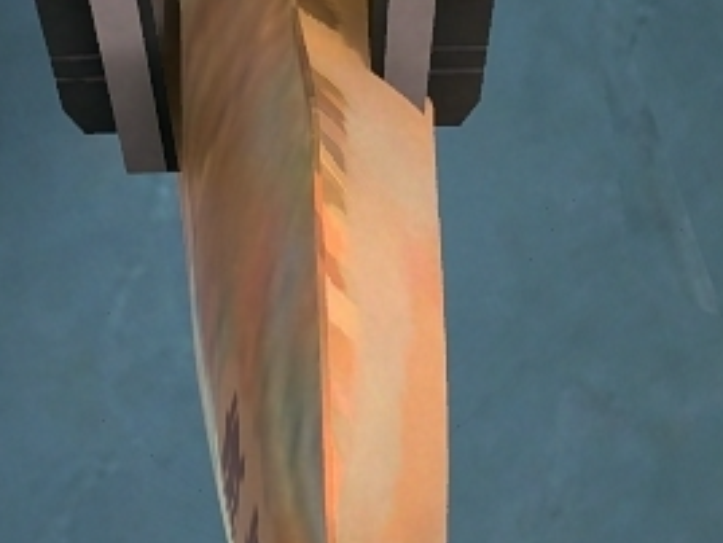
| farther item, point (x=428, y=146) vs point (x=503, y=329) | Point (x=503, y=329) |
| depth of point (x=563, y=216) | 444 mm |
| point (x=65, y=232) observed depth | 379 mm |
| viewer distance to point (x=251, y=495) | 156 mm |
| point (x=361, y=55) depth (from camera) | 189 mm |
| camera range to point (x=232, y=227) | 175 mm |
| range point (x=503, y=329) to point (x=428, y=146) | 246 mm |
